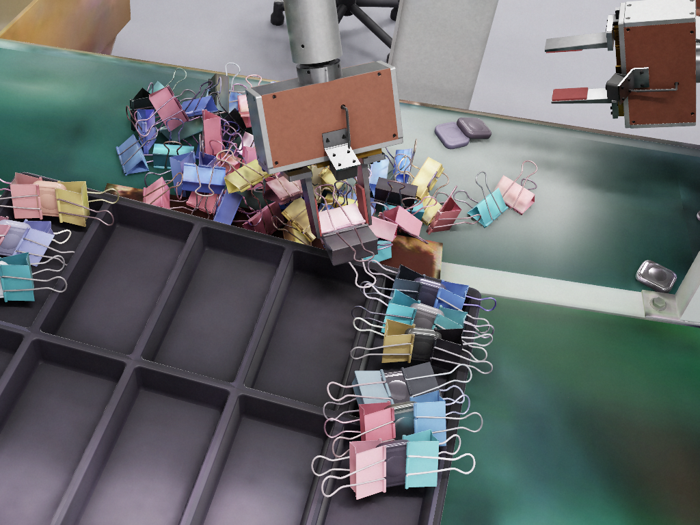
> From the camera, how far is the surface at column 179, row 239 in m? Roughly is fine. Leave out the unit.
1.2
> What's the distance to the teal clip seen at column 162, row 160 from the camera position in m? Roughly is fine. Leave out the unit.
1.3
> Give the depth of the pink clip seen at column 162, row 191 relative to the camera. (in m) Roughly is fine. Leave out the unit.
1.2
